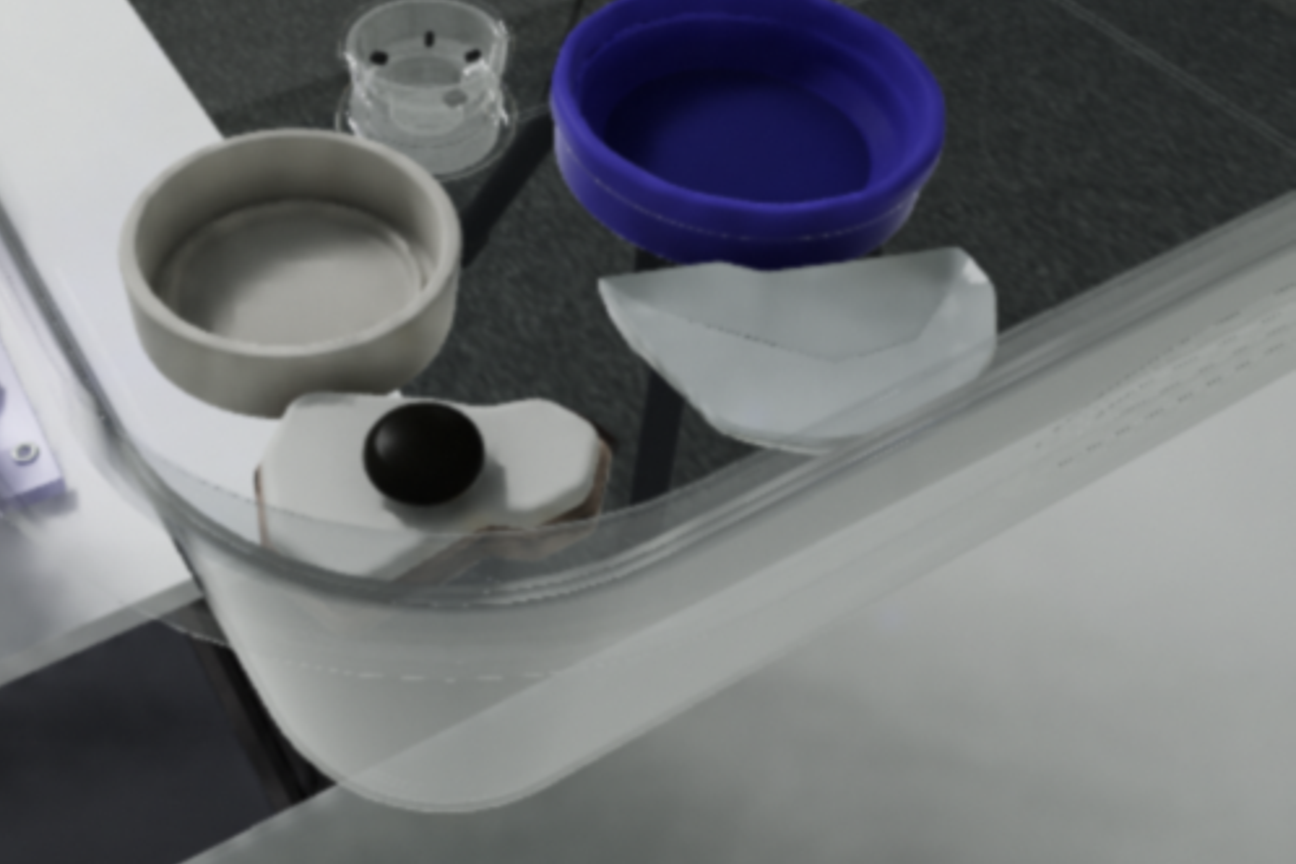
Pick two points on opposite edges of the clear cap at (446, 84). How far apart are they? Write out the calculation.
Actual span ≈ 1.6 cm
Edge pixels: (348, 84), (504, 84)
Span in the image = 504 − 348 = 156 px
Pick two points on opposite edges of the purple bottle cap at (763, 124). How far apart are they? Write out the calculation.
Actual span ≈ 3.9 cm
Edge pixels: (554, 124), (944, 124)
Span in the image = 944 − 554 = 390 px
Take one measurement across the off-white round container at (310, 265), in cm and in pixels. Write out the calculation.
Actual span ≈ 3.0 cm
Edge pixels: (130, 304), (460, 233)
Span in the image = √((460 − 130)² + (304 − 233)²) = 338 px
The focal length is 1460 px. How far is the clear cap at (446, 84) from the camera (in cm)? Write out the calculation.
Depth = focal length × actual span / span in the image = 1460 × 1.6 / 156 = 15.0 cm
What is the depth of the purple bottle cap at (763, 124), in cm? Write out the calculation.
Depth = focal length × actual span / span in the image = 1460 × 3.9 / 390 = 14.6 cm
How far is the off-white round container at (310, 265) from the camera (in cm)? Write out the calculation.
Depth = focal length × actual span / span in the image = 1460 × 3.0 / 338 = 13.0 cm
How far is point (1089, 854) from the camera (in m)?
0.41
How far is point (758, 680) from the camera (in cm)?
45.0
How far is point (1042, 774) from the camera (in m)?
0.43
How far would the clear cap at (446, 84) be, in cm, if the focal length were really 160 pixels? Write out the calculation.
Depth = focal length × actual span / span in the image = 160 × 1.6 / 156 = 1.6 cm
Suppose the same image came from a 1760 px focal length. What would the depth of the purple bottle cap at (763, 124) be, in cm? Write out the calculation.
Depth = focal length × actual span / span in the image = 1760 × 3.9 / 390 = 17.6 cm
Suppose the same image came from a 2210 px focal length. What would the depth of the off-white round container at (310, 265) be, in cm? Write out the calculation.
Depth = focal length × actual span / span in the image = 2210 × 3.0 / 338 = 19.6 cm
